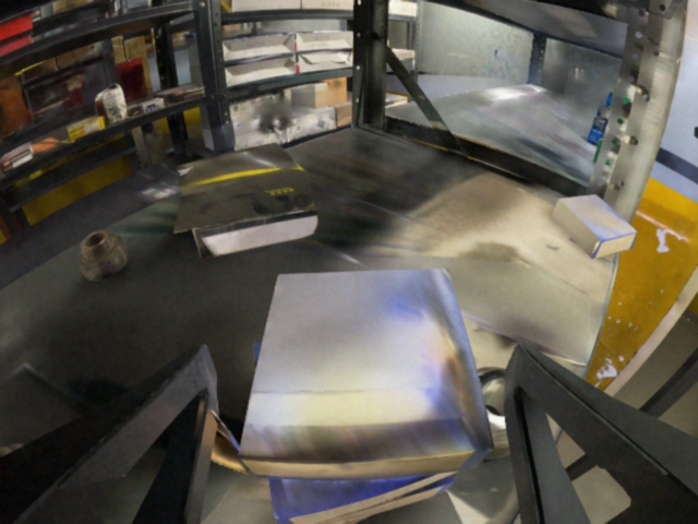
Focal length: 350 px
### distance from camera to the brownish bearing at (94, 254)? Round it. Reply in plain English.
The brownish bearing at (94, 254) sits about 23 centimeters away.

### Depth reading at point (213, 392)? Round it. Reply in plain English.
It's 9 centimeters away.

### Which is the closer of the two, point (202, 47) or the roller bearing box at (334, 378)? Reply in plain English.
It looks like the roller bearing box at (334, 378) is nearer.

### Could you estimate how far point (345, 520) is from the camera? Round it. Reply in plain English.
Looks like 11 centimeters.

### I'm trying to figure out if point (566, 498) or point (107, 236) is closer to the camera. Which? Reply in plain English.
It's point (566, 498).

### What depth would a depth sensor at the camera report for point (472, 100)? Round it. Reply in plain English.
I'd estimate 66 centimeters.

